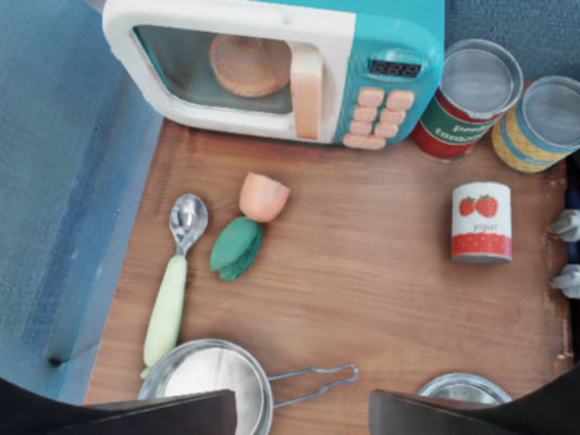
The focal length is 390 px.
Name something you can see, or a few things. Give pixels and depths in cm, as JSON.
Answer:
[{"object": "stove knob", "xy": [575, 228], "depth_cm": 31.6}, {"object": "tin can", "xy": [543, 140], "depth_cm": 30.5}, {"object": "silver pan", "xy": [196, 368], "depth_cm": 32.2}]

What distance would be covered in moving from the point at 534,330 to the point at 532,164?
0.144 metres

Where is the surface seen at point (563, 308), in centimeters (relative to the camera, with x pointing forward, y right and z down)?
(32.6, 23.5, 7.8)

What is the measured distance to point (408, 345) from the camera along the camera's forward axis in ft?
1.058

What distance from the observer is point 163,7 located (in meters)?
0.229

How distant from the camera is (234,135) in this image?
373 millimetres

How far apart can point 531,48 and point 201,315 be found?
1.261 ft

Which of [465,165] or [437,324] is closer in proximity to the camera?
[437,324]

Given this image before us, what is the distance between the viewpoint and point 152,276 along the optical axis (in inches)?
13.47

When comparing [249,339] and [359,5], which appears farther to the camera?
[249,339]

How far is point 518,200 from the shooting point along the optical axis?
351 mm

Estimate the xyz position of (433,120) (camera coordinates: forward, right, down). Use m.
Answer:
(0.319, 0.118, -0.080)

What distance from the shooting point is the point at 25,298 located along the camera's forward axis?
0.399 metres

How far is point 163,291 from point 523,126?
0.323m

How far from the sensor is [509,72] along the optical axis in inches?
11.76

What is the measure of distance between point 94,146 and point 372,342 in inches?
14.72

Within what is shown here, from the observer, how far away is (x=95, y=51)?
45.2 centimetres
